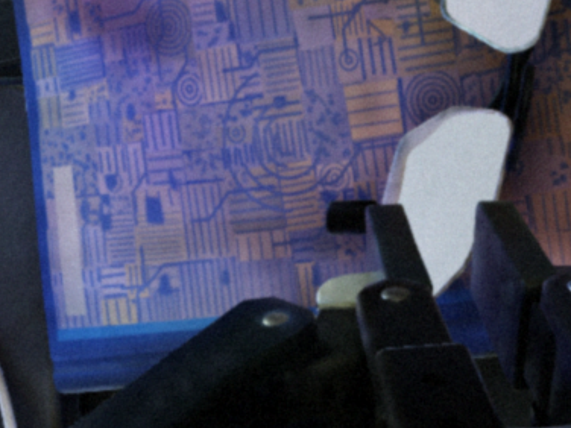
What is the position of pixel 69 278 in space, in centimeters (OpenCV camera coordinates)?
(-7.2, 2.2, 29.2)

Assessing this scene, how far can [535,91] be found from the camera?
24.5 cm

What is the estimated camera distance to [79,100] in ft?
0.953

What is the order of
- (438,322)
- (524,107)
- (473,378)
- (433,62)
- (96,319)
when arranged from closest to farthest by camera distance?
(473,378)
(438,322)
(524,107)
(433,62)
(96,319)

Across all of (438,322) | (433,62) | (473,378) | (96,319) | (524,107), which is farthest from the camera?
(96,319)

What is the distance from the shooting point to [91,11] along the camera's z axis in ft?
0.947

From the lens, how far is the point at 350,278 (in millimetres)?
146

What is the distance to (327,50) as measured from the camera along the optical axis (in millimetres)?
263

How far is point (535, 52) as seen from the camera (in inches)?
9.62

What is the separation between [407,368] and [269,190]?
17.1 cm

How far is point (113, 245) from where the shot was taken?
28.7cm

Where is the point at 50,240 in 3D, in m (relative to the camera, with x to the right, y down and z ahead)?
(-0.079, 0.009, 0.294)

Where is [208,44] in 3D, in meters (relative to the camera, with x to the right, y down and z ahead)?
(-0.024, -0.053, 0.274)

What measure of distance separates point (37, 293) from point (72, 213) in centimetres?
6.1

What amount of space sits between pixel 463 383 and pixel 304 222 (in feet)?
0.557

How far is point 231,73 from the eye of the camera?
27.2 centimetres

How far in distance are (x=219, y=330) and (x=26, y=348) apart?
0.239 meters

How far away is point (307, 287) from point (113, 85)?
92 millimetres

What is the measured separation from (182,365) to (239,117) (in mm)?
167

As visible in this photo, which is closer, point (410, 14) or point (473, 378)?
point (473, 378)

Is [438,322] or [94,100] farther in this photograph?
[94,100]

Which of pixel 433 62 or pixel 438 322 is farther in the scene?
pixel 433 62

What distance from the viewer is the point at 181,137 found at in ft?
0.913
